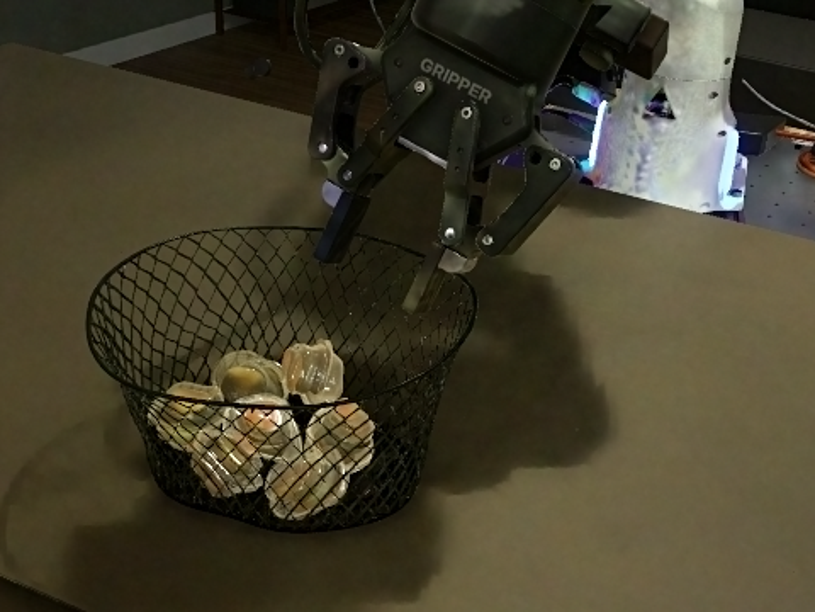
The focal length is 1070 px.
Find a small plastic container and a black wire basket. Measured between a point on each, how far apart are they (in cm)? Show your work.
Small plastic container: pixel (326, 381), depth ≈ 62.5 cm
Black wire basket: pixel (411, 481), depth ≈ 59.0 cm
Gap across the image ≈ 7.5 cm
Depth gap = 62.5 - 59.0 = 3.5 cm
Distance = √(gap across the image² + depth gap²) = √(7.5² + 3.5²) = 8.3 cm
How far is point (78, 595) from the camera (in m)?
0.520
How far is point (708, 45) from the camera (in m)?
1.063
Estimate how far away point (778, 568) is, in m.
0.582
